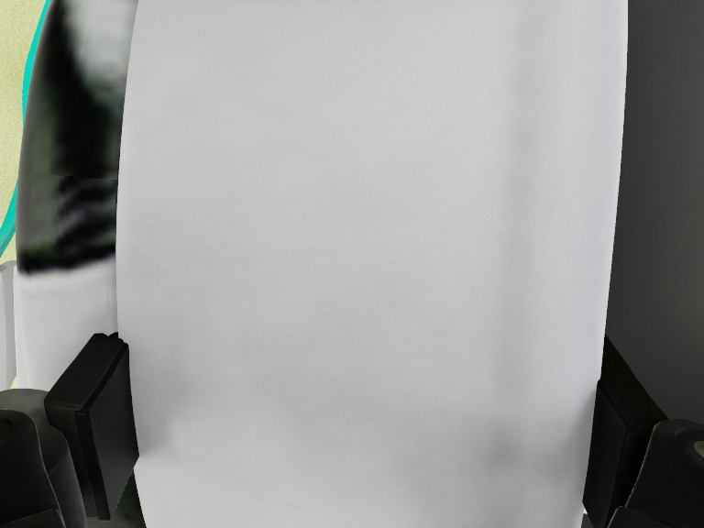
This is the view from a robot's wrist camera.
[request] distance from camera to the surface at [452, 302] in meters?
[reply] 0.093 m
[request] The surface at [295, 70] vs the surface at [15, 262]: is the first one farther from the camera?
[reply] no
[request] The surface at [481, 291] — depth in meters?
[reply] 0.091 m
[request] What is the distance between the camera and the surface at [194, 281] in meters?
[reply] 0.106 m
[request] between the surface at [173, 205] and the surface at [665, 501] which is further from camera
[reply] the surface at [173, 205]
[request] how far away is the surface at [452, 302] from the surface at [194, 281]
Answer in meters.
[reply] 0.042 m
